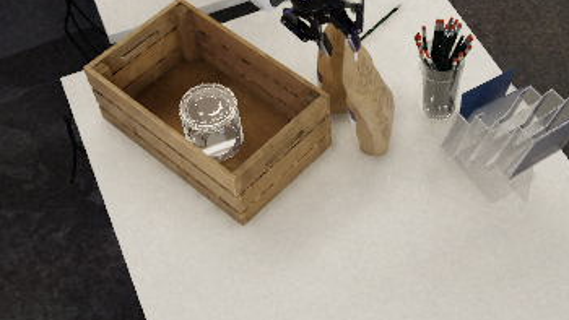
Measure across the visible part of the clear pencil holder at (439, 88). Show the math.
Actual size ≈ 6.6 cm
Opposite edges: (419, 86), (458, 90)
Size in pixels = √((458 - 419)² + (90 - 86)²) = 39 px
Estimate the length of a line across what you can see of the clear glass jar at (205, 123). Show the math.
Actual size ≈ 9.5 cm
Opposite edges: (183, 129), (238, 115)
Size in pixels = √((238 - 183)² + (129 - 115)²) = 57 px
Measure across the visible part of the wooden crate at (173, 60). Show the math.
Actual size ≈ 38.6 cm
Opposite edges: (125, 36), (302, 173)
Size in pixels = √((302 - 125)² + (173 - 36)²) = 224 px
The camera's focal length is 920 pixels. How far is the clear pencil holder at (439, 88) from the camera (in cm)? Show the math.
Distance from the camera = focal length × actual size / size in pixels = 920 × 6.6 / 39 = 155.7 cm
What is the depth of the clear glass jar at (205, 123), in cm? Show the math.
Distance from the camera = focal length × actual size / size in pixels = 920 × 9.5 / 57 = 153.3 cm
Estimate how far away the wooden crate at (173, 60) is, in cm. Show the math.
Distance from the camera = focal length × actual size / size in pixels = 920 × 38.6 / 224 = 158.5 cm
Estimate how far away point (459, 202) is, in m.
1.518
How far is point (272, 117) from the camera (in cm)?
162.6
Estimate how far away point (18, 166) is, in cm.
247.9
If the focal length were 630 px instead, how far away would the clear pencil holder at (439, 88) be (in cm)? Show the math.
Distance from the camera = focal length × actual size / size in pixels = 630 × 6.6 / 39 = 106.6 cm
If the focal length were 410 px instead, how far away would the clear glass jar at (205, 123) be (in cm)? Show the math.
Distance from the camera = focal length × actual size / size in pixels = 410 × 9.5 / 57 = 68.3 cm
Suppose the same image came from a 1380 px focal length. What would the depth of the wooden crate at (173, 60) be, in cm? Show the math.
Distance from the camera = focal length × actual size / size in pixels = 1380 × 38.6 / 224 = 237.8 cm
